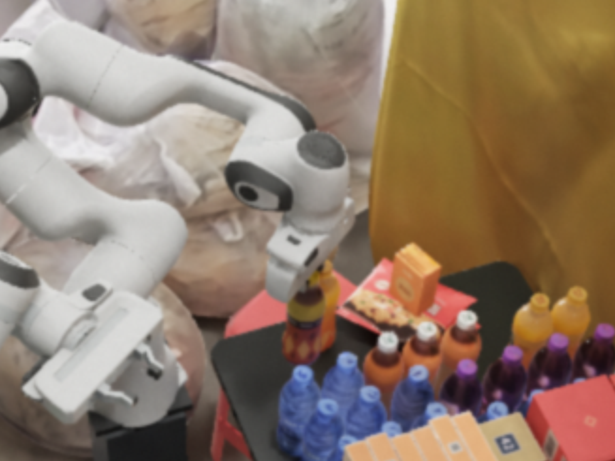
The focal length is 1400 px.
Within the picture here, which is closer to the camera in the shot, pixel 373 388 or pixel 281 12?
pixel 373 388

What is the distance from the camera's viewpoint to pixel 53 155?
2069 millimetres

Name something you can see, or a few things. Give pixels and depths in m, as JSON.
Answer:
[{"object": "red box", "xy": [599, 458], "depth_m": 1.995}]

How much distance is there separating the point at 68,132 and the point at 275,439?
1181 mm

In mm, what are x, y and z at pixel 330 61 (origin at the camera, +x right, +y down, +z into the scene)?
(54, -404, 3371)

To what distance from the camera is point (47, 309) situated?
1.816 metres

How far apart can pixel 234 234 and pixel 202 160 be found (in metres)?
0.207

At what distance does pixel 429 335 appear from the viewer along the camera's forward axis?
7.282ft

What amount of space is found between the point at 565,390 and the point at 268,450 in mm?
527

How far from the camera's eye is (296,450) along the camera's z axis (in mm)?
2291

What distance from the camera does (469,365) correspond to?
2.200 metres

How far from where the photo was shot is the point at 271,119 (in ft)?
6.732

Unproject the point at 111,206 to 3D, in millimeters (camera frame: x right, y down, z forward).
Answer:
(-291, -36, 2082)

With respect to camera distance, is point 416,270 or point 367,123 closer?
point 416,270

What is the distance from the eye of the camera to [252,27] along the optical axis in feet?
11.068

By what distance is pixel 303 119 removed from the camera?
207.2 cm

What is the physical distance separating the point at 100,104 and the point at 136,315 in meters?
0.324

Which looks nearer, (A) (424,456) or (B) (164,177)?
(A) (424,456)
